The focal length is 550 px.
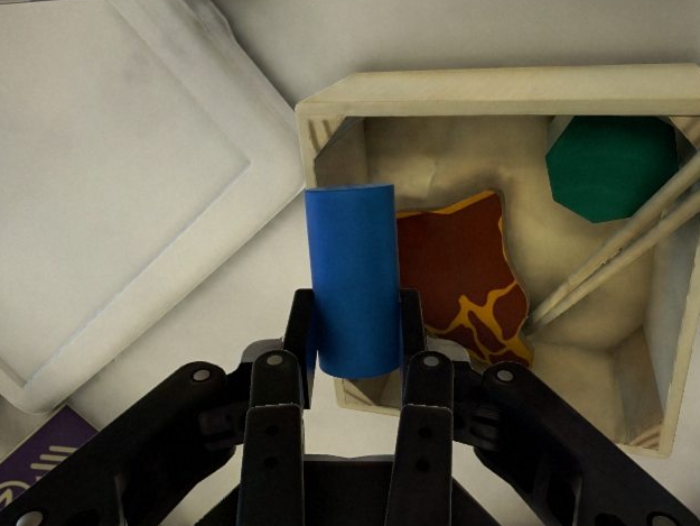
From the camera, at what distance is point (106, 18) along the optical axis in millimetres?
254

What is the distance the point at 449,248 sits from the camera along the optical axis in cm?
24.0

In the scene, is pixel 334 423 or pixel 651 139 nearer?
pixel 651 139

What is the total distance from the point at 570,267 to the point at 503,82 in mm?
95

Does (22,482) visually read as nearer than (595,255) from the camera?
No

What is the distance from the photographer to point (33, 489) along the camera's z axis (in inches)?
4.45

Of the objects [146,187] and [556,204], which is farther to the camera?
[146,187]

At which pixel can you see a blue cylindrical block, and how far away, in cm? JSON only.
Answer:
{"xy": [354, 242], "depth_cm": 17.1}

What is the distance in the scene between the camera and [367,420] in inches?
13.04

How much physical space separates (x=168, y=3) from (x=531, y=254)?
7.49 inches

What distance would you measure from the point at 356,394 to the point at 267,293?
3.82 inches

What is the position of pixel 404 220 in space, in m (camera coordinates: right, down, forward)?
(0.025, -0.019, 0.245)

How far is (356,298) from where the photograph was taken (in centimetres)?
17.4

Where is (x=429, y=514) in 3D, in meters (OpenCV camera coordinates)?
(0.015, 0.045, 0.100)

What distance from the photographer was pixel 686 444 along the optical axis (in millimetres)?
268

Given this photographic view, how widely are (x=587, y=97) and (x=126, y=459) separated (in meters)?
0.151

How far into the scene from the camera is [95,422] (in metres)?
0.425

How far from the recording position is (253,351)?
0.161m
